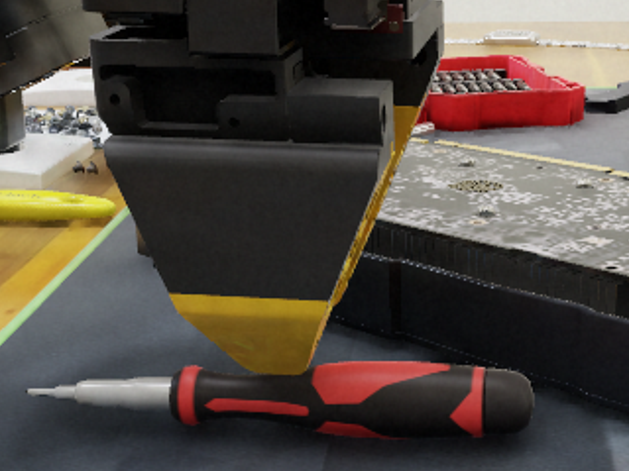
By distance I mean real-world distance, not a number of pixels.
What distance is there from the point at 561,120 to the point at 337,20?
47.4 cm

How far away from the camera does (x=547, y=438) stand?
0.34 m

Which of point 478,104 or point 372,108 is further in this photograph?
point 478,104

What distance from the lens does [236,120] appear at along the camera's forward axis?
29.0cm

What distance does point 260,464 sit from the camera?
1.080 ft

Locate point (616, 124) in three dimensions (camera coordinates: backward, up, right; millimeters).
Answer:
(-732, 63, 171)

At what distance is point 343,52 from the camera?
0.29 m

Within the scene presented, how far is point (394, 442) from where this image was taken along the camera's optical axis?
338 millimetres

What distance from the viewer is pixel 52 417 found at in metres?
0.36

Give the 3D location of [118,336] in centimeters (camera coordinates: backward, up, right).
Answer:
(-42.5, -3.3, -6.2)

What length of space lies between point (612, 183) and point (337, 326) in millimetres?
111

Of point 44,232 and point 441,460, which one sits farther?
point 44,232

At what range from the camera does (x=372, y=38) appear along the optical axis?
0.954 ft

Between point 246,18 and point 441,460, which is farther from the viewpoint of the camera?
point 441,460

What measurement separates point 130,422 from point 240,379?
0.119ft

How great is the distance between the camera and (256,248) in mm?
286

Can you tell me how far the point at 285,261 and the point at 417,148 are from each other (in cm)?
24.1
